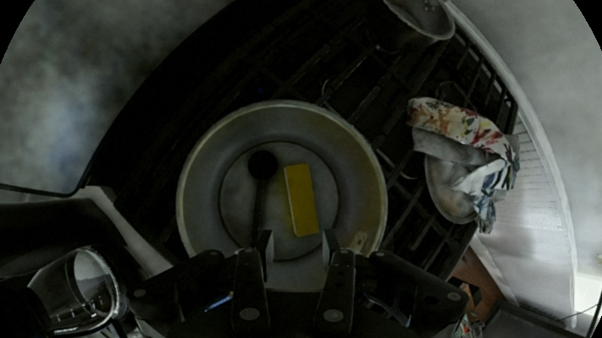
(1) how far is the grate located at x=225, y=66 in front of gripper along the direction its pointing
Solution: 14 centimeters
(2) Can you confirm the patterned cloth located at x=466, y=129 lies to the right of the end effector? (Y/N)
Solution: Y
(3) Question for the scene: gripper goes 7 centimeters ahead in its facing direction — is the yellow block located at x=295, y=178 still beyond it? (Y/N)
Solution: Y
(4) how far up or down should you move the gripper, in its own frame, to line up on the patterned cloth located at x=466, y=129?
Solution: up 11 centimeters
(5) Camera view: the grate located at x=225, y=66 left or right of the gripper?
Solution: left
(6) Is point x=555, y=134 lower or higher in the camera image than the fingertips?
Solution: higher
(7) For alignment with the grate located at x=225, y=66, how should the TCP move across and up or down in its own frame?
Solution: left 11 centimeters; up 19 centimeters
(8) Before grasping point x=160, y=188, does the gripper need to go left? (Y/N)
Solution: Y
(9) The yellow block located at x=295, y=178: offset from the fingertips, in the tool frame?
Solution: left 1 centimeter; up 4 centimeters; forward 10 centimeters
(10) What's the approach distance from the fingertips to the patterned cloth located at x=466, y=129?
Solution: 11 centimeters
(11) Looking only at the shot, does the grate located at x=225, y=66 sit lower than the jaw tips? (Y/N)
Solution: N
